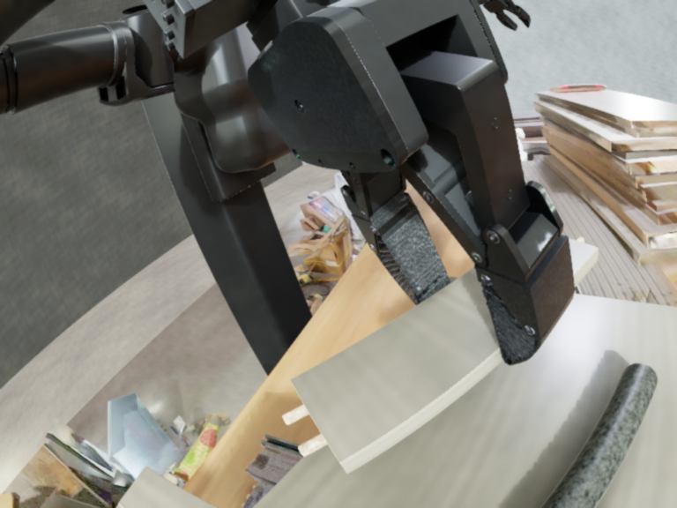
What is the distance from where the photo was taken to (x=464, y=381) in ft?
0.441

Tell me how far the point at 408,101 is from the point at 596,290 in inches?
17.42

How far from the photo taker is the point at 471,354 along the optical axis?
0.145m

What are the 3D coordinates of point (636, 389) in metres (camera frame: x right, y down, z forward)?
(0.157, 0.072, 0.114)

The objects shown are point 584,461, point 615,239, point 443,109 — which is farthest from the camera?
point 615,239

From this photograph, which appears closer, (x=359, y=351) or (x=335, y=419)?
(x=335, y=419)

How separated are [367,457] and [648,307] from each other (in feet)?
0.799

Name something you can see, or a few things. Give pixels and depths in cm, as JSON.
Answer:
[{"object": "short grey plank", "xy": [345, 392], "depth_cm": 14.9}]

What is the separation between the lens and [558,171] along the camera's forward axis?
0.728 meters

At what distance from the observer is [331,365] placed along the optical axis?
168 millimetres

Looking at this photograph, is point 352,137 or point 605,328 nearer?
point 352,137

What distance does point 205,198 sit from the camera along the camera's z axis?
0.688 meters

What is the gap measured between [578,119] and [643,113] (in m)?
0.155

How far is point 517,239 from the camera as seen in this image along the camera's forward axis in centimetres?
9.2

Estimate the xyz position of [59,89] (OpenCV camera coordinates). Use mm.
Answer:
(-318, -188, 248)

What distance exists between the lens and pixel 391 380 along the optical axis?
5.81 inches

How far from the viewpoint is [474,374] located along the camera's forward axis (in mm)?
137

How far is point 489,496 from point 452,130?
167 mm
